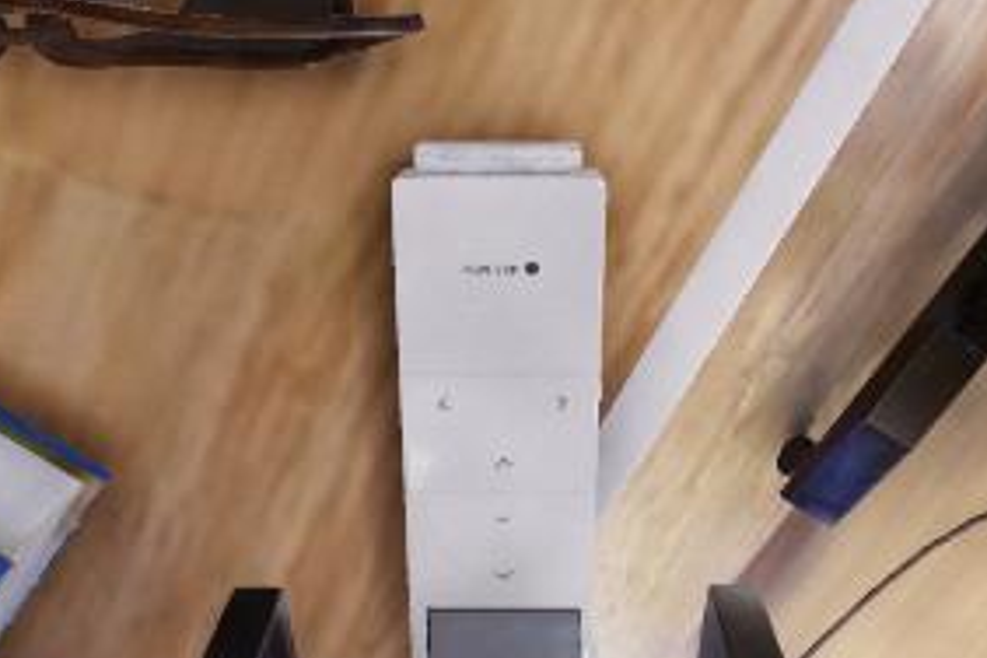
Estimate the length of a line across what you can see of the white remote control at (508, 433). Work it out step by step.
Real span ≈ 4.0 cm
Endpoints: (403, 433), (598, 433)
Span in the image = 598 − 403 = 195 px
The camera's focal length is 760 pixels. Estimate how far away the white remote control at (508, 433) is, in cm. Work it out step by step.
Depth = focal length × real span ÷ span in the image = 760 × 4.0 ÷ 195 = 15.6 cm
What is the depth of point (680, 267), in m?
0.163
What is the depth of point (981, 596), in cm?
105.9
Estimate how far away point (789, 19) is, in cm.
14.9
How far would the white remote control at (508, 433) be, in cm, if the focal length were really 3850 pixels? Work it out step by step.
Depth = focal length × real span ÷ span in the image = 3850 × 4.0 ÷ 195 = 79.0 cm
